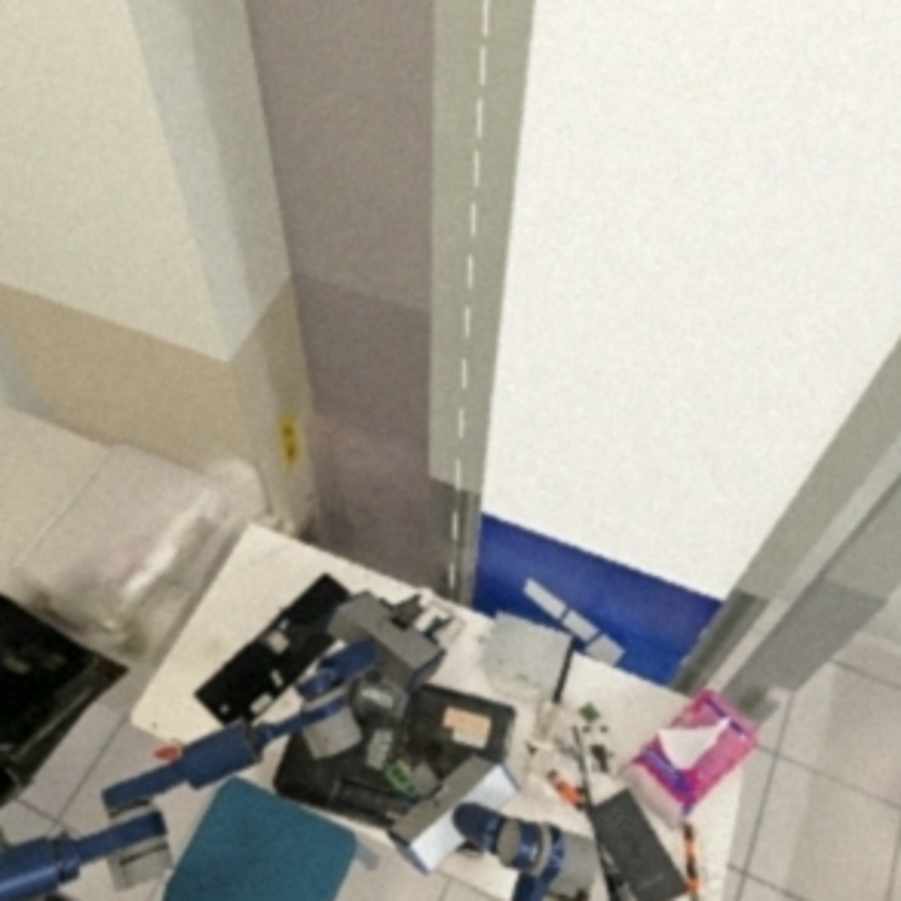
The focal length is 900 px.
Operator: What's the actual width of the pink tissue pack? Tell me briefly.
Robot: Just about 0.4ft.
Operator: real length of the pink tissue pack? Tell me briefly.
Robot: I'd put the pink tissue pack at 0.6ft.
Operator: Order the dark grey vented cover at (663,878) and the white wrapped package by distance to the camera: which is closest? Reply in plain English.
Robot: The dark grey vented cover, by the look of it.
Operator: Can you estimate how far the dark grey vented cover at (663,878) is from the pink tissue pack at (703,758)? Tell me briefly.
Robot: Best guess: 0.6ft.
Operator: Checking: how far is the pink tissue pack from my camera right now? Tell me briefly.
Robot: It's 4.1ft away.
